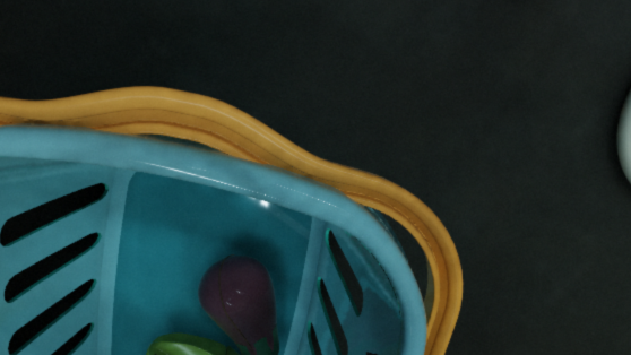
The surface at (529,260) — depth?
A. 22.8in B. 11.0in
B
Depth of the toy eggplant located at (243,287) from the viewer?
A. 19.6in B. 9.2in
B
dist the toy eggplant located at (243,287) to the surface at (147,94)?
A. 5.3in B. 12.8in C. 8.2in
A
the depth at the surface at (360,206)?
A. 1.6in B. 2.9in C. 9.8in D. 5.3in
D
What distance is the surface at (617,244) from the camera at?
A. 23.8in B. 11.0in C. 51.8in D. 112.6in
B
